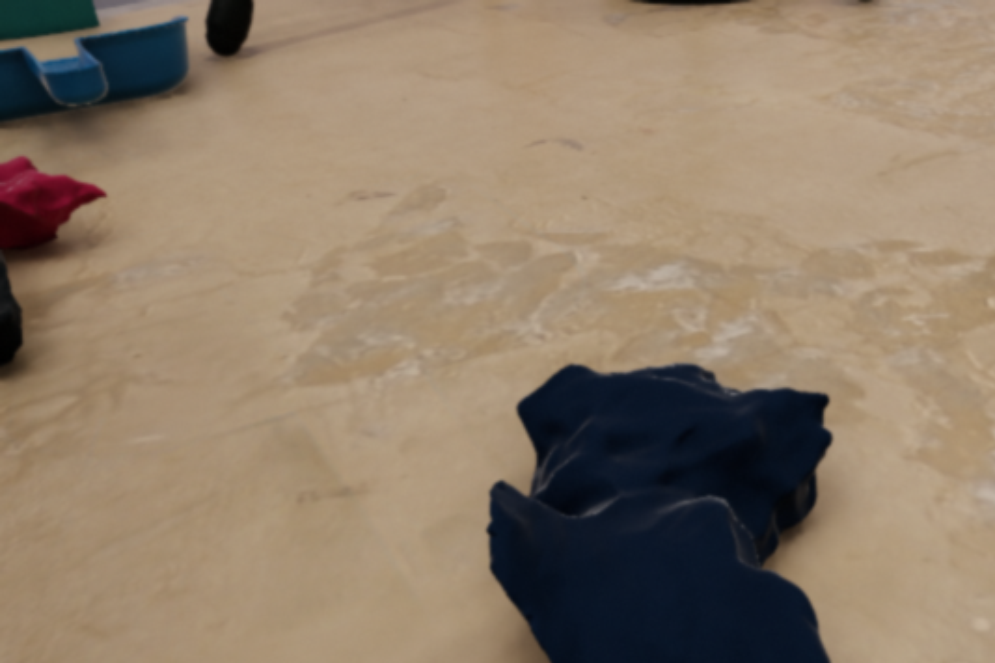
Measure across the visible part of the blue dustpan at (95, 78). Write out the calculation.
True size ≈ 2.6 cm
Endpoints: (87, 36), (101, 105)
Size in the image = √((101 − 87)² + (105 − 36)²) = 70 px
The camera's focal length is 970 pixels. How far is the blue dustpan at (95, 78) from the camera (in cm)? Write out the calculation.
Depth = focal length × true size / size in the image = 970 × 2.6 / 70 = 36.0 cm
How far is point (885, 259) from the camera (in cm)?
24.0
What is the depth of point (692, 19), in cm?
46.9
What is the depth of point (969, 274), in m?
0.231
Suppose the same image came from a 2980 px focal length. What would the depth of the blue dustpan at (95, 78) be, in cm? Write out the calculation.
Depth = focal length × true size / size in the image = 2980 × 2.6 / 70 = 110.7 cm
